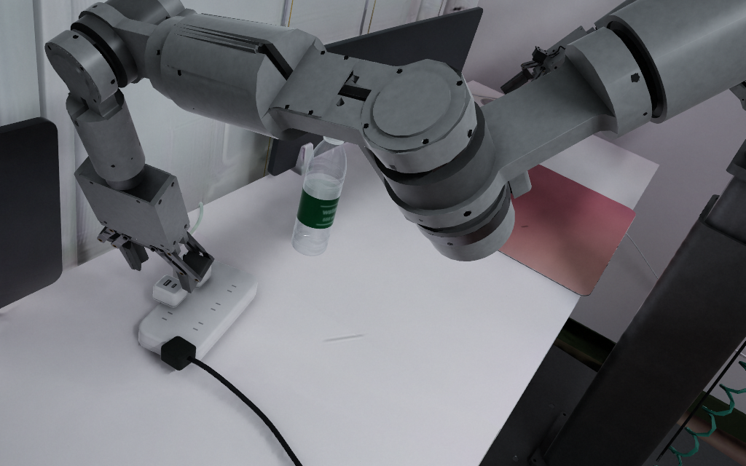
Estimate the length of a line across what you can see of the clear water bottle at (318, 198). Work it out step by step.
True size ~ 6.0 cm
Edge pixels: (300, 194), (338, 203)
Size in the image = sqrt((338 - 300)**2 + (203 - 194)**2) = 39 px
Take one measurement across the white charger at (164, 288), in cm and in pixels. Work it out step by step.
True size ~ 4.4 cm
Edge pixels: (154, 284), (185, 297)
Size in the image = sqrt((185 - 154)**2 + (297 - 284)**2) = 34 px
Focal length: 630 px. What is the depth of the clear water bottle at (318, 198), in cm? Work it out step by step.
Distance = focal length * true size / size in the image = 630 * 6.0 / 39 = 96.9 cm
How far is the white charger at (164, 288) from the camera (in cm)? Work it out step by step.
Distance = focal length * true size / size in the image = 630 * 4.4 / 34 = 81.5 cm
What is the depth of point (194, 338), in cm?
79.1
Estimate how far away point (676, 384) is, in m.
0.992
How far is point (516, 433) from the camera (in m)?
1.260
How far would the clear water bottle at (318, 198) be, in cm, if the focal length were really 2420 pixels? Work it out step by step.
Distance = focal length * true size / size in the image = 2420 * 6.0 / 39 = 372.3 cm
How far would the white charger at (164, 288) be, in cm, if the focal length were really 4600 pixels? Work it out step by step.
Distance = focal length * true size / size in the image = 4600 * 4.4 / 34 = 595.3 cm
